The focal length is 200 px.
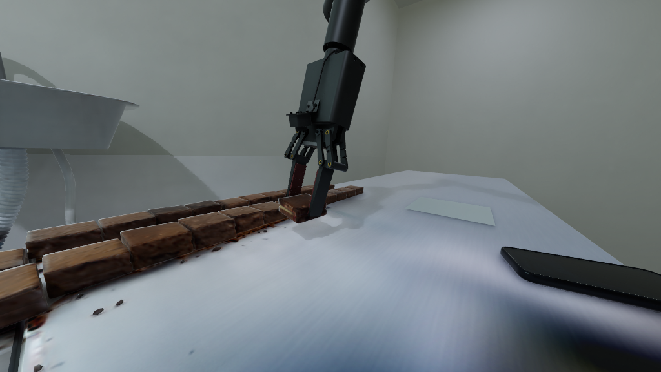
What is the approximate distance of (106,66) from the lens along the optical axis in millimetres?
694

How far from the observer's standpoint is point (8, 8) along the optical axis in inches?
21.34

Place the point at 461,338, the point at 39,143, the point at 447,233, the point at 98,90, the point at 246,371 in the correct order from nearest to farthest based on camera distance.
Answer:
the point at 246,371, the point at 461,338, the point at 447,233, the point at 39,143, the point at 98,90

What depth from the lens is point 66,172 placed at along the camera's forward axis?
1.971ft

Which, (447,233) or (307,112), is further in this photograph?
(447,233)

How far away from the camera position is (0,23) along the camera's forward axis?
53.7 cm

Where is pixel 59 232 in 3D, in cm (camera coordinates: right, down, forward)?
(-35.9, 6.1, 26.3)

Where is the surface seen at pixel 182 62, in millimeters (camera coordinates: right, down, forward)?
(-645, -536, 864)

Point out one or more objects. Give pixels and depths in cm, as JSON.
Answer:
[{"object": "black phone", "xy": [580, 273], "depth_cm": 23.5}, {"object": "flat rectangular sheet", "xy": [453, 211], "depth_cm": 50.9}]

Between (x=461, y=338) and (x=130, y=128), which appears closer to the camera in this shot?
(x=461, y=338)

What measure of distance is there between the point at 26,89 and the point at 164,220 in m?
0.471

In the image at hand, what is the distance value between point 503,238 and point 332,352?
37.7 cm

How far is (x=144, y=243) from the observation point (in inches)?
8.93

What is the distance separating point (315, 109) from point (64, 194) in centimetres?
95.0

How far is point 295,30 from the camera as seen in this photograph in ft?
4.368

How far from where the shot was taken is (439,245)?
12.52 inches

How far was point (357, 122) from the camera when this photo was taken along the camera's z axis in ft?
7.064

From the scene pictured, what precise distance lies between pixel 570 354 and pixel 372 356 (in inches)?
5.88
